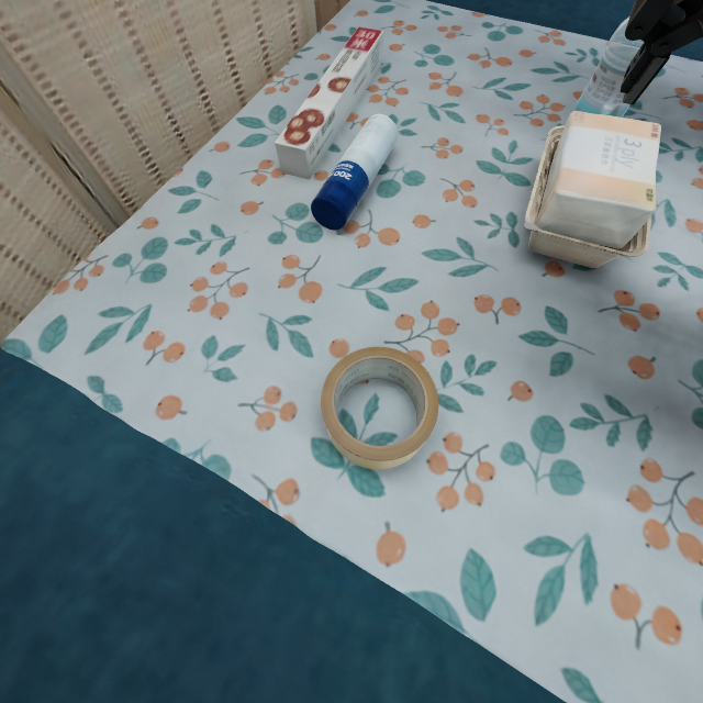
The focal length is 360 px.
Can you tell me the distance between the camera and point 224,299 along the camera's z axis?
0.41 metres

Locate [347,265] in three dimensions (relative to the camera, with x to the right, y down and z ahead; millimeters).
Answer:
(-5, -101, 428)

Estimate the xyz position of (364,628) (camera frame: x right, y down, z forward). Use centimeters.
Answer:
(1.0, 21.1, 27.6)

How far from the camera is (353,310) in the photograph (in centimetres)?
40.1

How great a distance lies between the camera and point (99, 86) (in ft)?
1.75

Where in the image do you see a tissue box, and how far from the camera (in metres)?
(587, 178), 0.362 metres

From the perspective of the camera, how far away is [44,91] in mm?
500

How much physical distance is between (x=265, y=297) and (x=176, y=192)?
0.22 metres

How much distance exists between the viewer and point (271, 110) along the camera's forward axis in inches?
22.20

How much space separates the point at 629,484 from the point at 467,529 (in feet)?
0.49

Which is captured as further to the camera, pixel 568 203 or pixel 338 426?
pixel 568 203

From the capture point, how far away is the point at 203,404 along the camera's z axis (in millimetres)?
356

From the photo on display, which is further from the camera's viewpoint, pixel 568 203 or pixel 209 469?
pixel 568 203

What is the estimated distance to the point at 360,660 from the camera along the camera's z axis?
0.27 m

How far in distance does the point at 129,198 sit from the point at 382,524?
27.86 inches

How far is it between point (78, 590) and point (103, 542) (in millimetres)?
36

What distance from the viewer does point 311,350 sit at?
380mm

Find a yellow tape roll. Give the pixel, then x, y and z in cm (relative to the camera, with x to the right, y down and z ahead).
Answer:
[421,390], at (6.0, 3.3, 31.2)

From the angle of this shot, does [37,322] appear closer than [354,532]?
No
